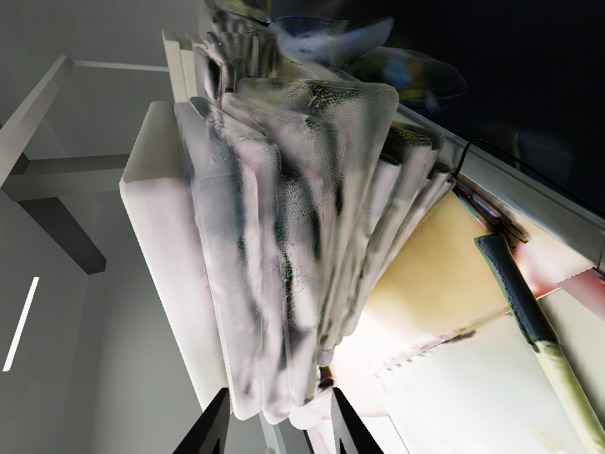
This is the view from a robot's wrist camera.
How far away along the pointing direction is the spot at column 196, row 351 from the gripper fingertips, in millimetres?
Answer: 90 mm.
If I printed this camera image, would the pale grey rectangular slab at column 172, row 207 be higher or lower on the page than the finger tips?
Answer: Higher.
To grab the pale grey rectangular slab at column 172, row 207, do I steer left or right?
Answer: Left.
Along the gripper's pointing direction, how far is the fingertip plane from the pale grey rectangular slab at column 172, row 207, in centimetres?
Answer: 4.9 cm.
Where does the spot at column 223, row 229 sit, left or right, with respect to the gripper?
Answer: Left.
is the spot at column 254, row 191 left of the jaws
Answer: Yes.
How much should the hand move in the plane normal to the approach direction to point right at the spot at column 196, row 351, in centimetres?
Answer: Left by 7.7 cm, down by 6.1 cm.
